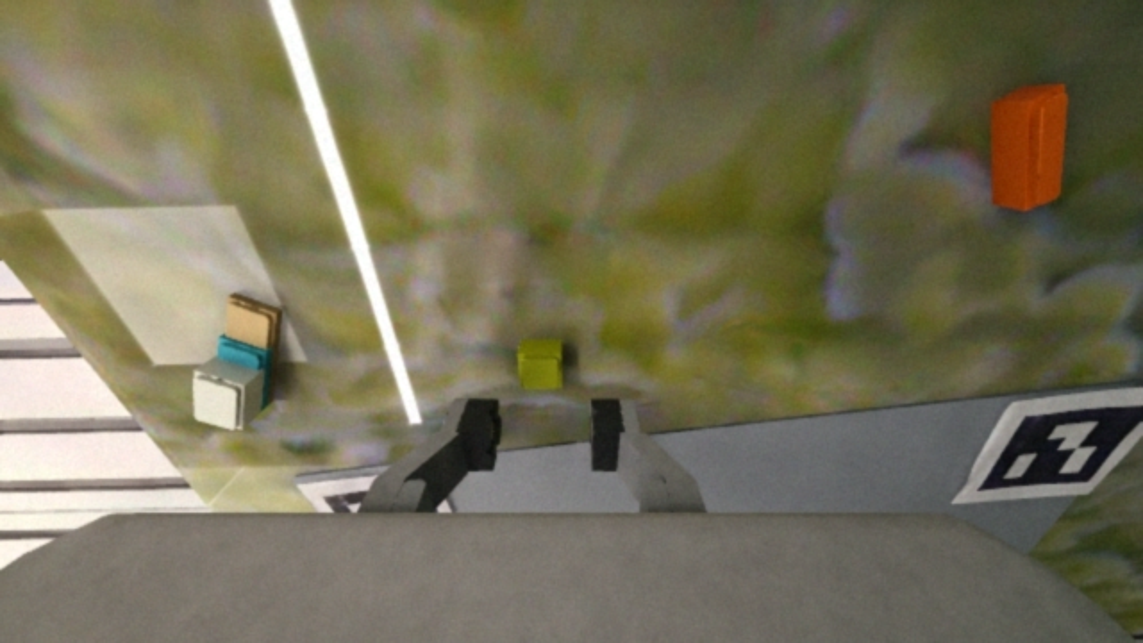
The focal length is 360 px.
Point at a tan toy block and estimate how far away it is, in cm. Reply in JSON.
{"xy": [245, 324], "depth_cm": 12.6}
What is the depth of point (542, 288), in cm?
12.6
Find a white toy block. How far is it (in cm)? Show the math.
Location: (220, 381)
Edges: (217, 426), (235, 362)
Span in the image = sqrt((235 - 217)^2 + (426 - 362)^2) = 66 px
True span: about 2.5 cm
Depth = focal length * true span / span in the image = 360 * 2.5 / 66 = 13.6 cm
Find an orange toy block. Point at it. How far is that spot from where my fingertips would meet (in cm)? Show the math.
Where the fingertips would meet: at (544, 411), depth: about 12.9 cm
Orange toy block: at (1034, 145), depth: about 9.6 cm
Ahead = object depth - fingertip depth = 9.6 - 12.9 = -3.3 cm
Right of the fingertips: about 13.3 cm
Down from the fingertips: about -7.8 cm
Total distance = sqrt(ahead^2 + right^2 + down^2) = sqrt((-3.3)^2 + 13.3^2 + (-7.8)^2) = 15.8 cm
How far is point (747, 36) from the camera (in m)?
0.092
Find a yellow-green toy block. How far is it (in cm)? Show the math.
Location: (542, 352)
Edges: (540, 339), (540, 388)
Span in the image = 388 - 339 = 49 px
True span: about 1.8 cm
Depth = focal length * true span / span in the image = 360 * 1.8 / 49 = 13.2 cm
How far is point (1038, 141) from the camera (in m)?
0.095
